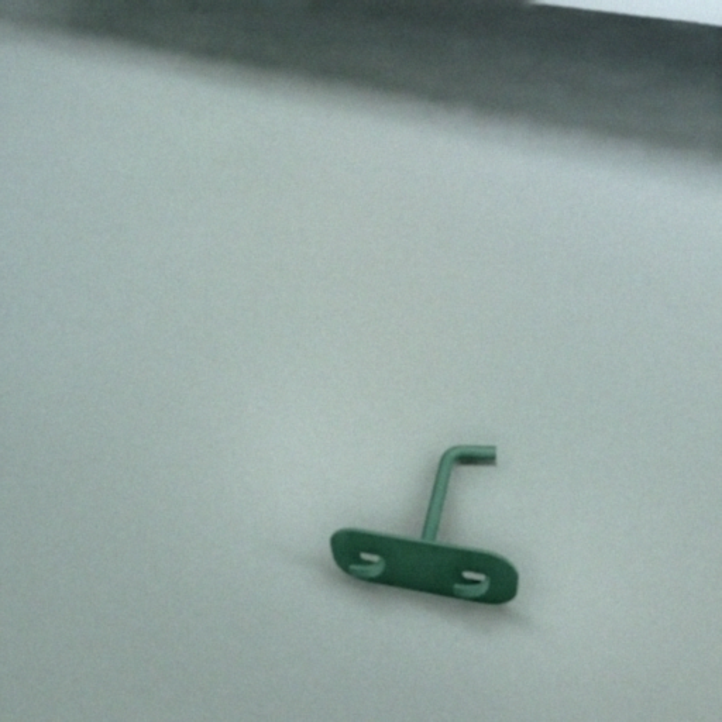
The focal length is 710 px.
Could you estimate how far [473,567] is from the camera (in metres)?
0.168

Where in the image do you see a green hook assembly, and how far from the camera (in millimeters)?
(447,568), 171 millimeters

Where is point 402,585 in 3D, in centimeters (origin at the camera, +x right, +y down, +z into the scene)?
(1.1, 5.7, 18.2)

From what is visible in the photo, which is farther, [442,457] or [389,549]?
[442,457]

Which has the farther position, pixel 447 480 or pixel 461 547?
pixel 447 480

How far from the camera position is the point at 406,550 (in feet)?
0.560

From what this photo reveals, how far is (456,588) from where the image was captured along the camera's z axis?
0.550 feet

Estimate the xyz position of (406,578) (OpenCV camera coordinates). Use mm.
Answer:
(12, 55, 179)

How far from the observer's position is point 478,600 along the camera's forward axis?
0.581 feet

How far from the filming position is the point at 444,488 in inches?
7.47

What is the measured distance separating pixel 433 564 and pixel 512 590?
20 millimetres

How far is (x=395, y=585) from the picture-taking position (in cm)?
18.3

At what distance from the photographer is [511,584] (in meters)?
0.168

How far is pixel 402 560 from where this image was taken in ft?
0.571

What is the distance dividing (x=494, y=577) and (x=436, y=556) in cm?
1.4
